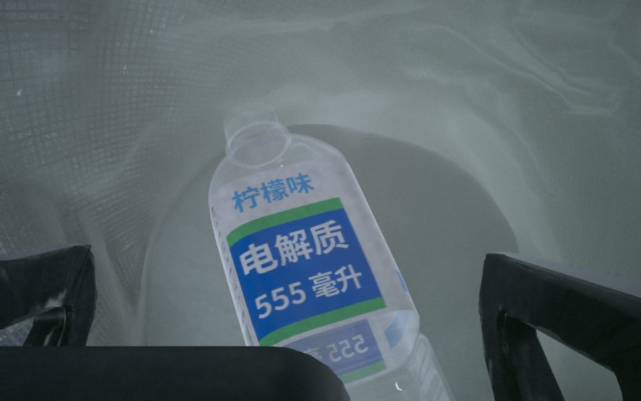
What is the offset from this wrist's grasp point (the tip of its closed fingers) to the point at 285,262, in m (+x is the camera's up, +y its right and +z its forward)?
(-0.006, -0.006, 0.107)

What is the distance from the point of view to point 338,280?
237 mm

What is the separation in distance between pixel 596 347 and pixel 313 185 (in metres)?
0.184

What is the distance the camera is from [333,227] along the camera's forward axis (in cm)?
25.0

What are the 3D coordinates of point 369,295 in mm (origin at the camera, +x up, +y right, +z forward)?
(-33, 17, 235)

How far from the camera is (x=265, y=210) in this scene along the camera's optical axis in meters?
0.255

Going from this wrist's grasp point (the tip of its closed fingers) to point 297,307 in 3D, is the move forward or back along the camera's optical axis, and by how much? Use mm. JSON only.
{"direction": "forward", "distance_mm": 97}

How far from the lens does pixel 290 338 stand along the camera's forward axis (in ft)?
0.741

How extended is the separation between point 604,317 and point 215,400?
0.052 meters

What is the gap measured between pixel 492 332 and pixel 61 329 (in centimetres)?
8.0

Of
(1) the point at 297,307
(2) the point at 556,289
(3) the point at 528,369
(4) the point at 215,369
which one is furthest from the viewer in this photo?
(1) the point at 297,307

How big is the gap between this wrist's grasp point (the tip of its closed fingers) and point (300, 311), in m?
0.099

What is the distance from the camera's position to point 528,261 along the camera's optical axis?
0.371 feet

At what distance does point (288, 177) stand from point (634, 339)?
0.649 ft

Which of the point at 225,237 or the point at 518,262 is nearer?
the point at 518,262

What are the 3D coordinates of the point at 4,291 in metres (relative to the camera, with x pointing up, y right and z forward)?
(-0.013, -0.046, 0.098)

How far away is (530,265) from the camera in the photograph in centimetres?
10.9

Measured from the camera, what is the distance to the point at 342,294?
23.4 centimetres

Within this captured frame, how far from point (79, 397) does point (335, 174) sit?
22.0 centimetres

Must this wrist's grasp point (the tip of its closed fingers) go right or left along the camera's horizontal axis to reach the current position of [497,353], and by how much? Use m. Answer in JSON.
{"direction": "right", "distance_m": 0.039}

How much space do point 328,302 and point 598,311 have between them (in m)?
0.155

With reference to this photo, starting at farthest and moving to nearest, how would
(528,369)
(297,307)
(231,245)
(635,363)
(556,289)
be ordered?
(231,245), (297,307), (528,369), (556,289), (635,363)

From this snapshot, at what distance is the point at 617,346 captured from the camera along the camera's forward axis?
77mm

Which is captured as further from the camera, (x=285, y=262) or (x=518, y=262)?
(x=285, y=262)

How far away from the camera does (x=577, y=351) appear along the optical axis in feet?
0.296

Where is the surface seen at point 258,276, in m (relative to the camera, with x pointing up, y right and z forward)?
(-0.027, -0.022, 0.240)

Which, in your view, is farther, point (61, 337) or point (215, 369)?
point (61, 337)
